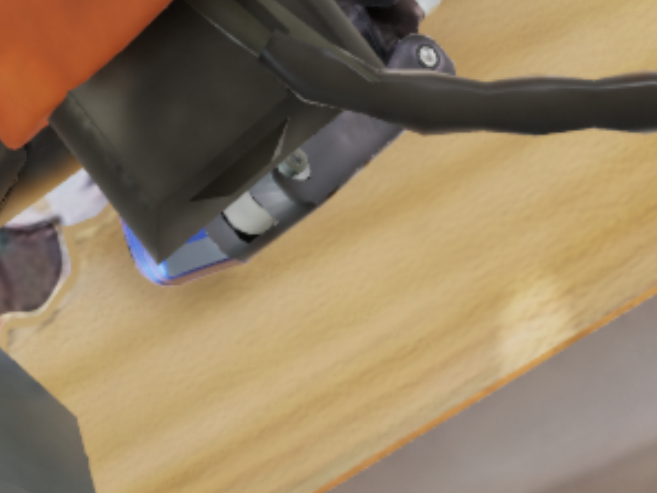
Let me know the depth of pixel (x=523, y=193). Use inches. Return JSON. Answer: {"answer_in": 22.9}
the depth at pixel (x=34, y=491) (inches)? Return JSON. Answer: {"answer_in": 11.0}
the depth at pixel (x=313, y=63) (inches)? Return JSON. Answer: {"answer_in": 13.3}
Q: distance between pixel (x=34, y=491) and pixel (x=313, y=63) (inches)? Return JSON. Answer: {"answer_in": 3.3}
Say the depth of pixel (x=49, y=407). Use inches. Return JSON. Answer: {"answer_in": 11.7}
